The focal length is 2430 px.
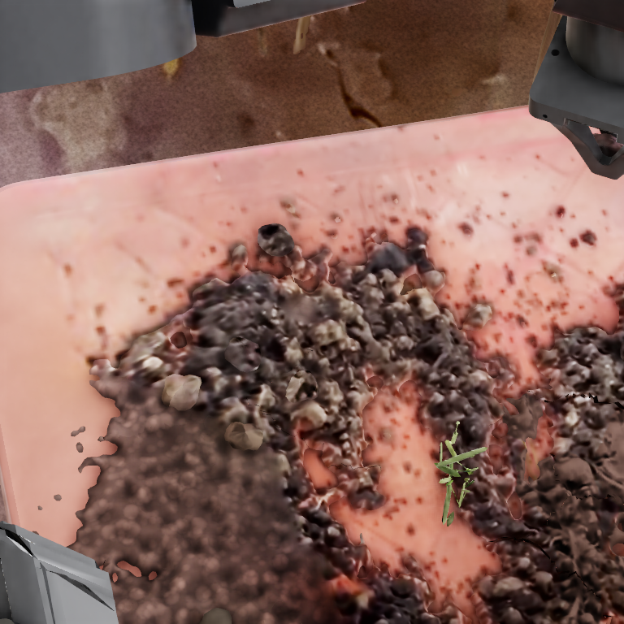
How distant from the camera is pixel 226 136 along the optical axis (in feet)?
6.954

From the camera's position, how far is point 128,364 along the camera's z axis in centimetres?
122.6

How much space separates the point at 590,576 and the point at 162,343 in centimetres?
24.4

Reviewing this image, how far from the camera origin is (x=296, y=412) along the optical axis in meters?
1.216

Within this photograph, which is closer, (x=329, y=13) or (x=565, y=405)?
(x=565, y=405)

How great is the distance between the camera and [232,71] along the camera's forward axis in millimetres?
2157

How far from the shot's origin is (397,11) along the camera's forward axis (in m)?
2.204

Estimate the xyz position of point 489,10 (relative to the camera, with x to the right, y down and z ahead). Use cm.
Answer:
(16.2, -27.5, 221.3)

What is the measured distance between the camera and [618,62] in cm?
114.4

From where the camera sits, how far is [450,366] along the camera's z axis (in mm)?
1240

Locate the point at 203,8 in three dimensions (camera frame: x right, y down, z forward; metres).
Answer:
(-0.043, -0.120, 0.959)

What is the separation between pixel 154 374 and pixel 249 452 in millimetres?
63

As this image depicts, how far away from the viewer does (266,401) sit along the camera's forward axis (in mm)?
1217

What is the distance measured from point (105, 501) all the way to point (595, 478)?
245 mm

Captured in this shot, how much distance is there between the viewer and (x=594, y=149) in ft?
4.047

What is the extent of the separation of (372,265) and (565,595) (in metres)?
0.202

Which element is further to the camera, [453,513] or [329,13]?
[329,13]

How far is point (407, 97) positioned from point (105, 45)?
1266 millimetres

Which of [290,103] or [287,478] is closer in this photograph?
[287,478]

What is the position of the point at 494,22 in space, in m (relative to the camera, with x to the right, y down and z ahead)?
(0.166, -0.263, 2.207)

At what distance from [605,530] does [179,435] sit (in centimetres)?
21.7
